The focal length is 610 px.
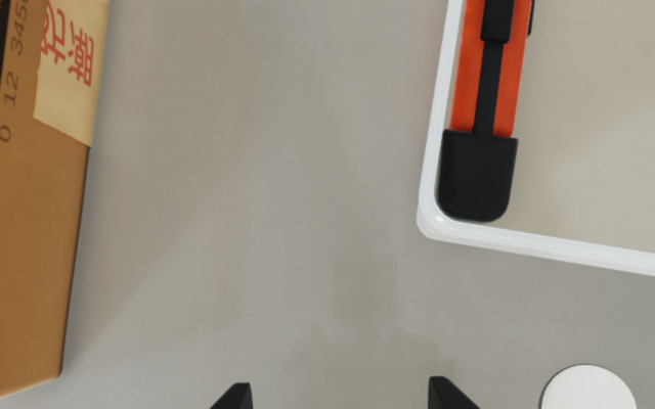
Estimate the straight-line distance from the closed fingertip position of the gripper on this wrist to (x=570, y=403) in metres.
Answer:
0.10

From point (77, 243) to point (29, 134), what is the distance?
4.4 centimetres

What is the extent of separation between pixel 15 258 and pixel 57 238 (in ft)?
0.07

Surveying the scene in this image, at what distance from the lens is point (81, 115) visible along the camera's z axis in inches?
7.62

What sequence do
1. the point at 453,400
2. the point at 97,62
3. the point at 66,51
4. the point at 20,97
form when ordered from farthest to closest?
the point at 97,62
the point at 66,51
the point at 20,97
the point at 453,400

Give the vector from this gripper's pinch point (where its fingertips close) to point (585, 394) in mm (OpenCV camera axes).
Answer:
(75, 19, 69)

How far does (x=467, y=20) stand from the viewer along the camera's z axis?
0.617 ft

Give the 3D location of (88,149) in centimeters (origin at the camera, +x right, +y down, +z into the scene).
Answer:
(-7.9, -1.8, 20.1)

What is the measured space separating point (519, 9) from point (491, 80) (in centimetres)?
2.4

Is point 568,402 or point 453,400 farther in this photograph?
point 568,402

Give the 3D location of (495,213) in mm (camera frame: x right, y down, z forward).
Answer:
(49, 3, 178)

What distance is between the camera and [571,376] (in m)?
0.18

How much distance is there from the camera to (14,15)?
0.513 feet

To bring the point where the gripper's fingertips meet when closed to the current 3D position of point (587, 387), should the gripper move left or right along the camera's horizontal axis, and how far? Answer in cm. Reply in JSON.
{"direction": "right", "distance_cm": 7.6}

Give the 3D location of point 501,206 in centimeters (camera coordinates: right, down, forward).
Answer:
(5.1, 0.0, 17.8)

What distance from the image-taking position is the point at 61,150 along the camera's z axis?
18.3 centimetres

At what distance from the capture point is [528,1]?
18.7cm

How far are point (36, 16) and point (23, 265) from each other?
0.223ft

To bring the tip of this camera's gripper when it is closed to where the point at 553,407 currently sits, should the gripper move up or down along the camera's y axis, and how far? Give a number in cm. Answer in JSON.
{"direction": "down", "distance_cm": 2.3}

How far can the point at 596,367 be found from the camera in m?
0.18

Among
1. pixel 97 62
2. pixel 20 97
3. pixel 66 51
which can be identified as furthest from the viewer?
pixel 97 62

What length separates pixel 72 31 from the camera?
18.5cm

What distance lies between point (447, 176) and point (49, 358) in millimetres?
131

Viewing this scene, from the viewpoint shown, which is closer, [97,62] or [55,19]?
[55,19]

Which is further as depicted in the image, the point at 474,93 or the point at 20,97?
the point at 474,93

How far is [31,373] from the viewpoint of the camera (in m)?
0.17

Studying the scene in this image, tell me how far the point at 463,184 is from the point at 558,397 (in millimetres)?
70
